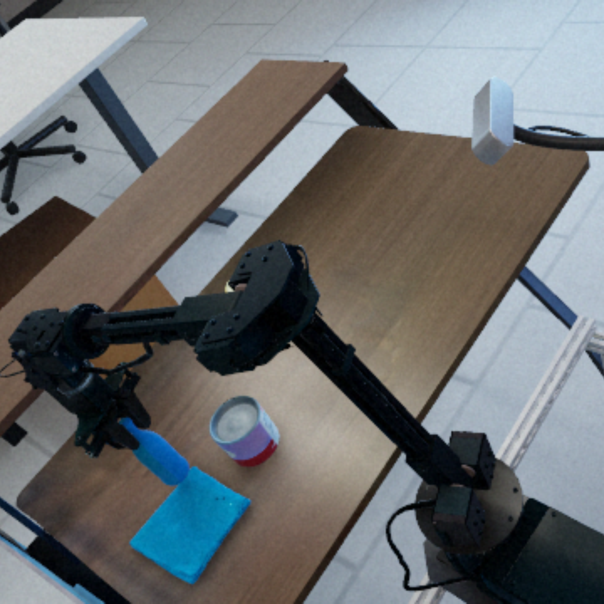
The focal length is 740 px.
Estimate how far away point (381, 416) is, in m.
0.59
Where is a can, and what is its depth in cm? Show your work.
Location: (249, 438)
Opposite edges: (220, 406), (270, 456)
Size in pixels = √((270 - 220)² + (456 - 406)²) = 71 px
True size ≈ 8.4 cm
Depth = focal length · true size / size in pixels = 740 · 8.4 / 71 = 87.5 cm
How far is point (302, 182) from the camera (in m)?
1.24
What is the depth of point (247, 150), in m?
1.11
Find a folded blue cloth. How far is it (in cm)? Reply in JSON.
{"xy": [187, 549], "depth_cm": 81.2}
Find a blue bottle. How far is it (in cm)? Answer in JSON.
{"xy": [161, 463], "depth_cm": 81.3}
